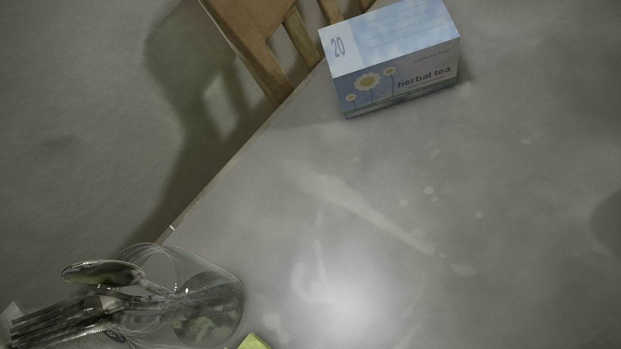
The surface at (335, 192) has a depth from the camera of 46.9 cm.
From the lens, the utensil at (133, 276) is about 34.7 cm away.
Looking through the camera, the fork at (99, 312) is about 31.8 cm away.
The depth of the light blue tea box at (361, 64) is 43.2 cm.
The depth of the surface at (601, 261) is 38.4 cm.
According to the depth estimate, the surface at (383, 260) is 42.7 cm from the camera.
